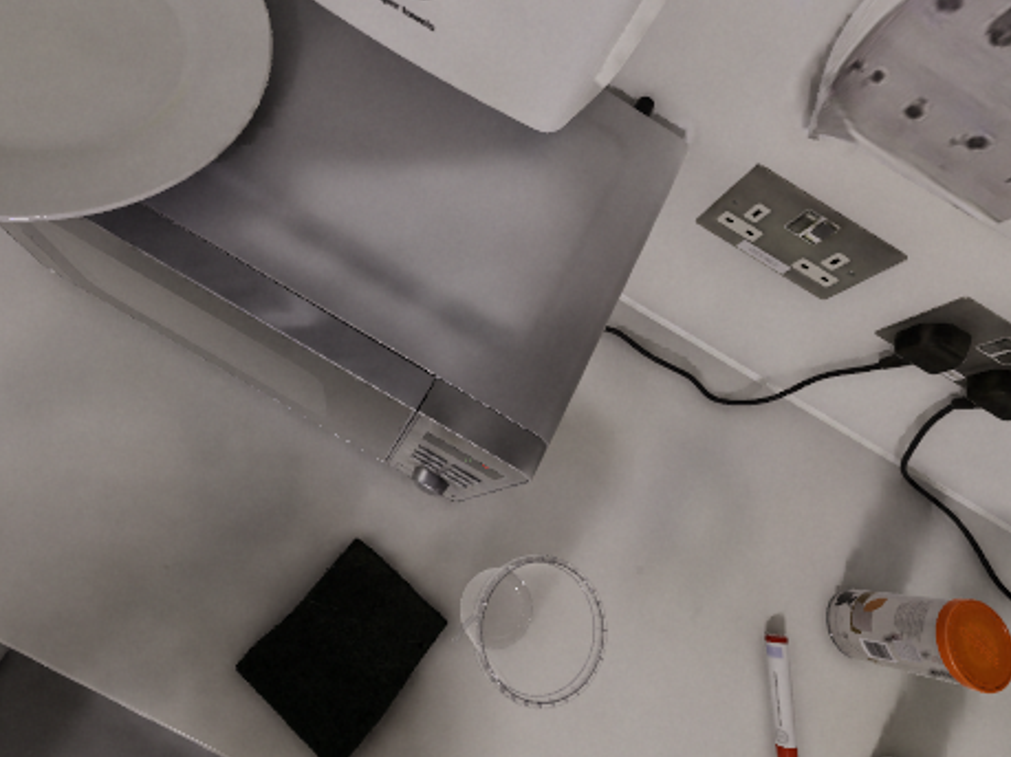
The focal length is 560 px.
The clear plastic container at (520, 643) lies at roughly 52 centimeters from the camera.
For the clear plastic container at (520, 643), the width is 10 centimeters.
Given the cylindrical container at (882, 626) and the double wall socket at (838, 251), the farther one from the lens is the cylindrical container.
